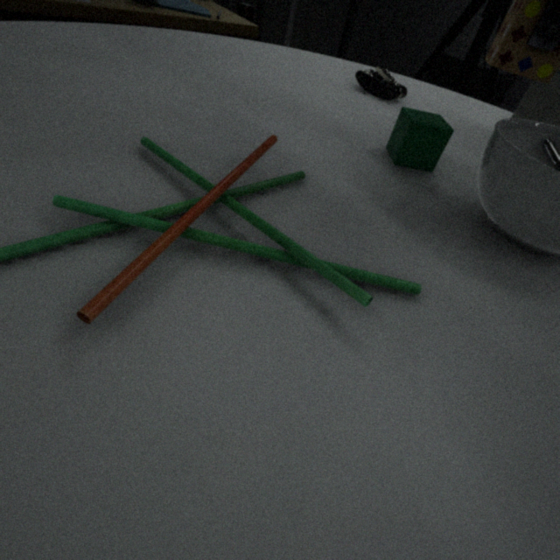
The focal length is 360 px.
| camera-nearest of the patterned cube @ [506, 52] and the green straw @ [13, 254] | The green straw |
| camera range to the green cube @ [429, 129] | 38.4 cm |
| the spot at pixel [185, 184] observed depth | 30.0 cm |
